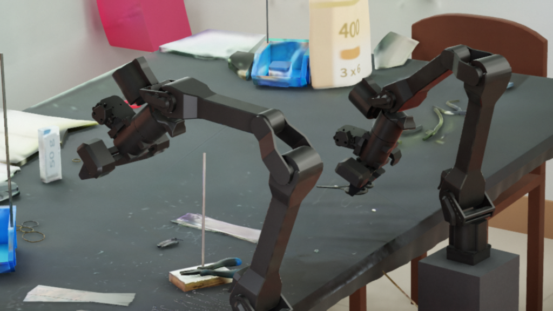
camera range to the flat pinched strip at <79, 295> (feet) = 11.6
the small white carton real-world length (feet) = 0.4
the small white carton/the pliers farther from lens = small white carton
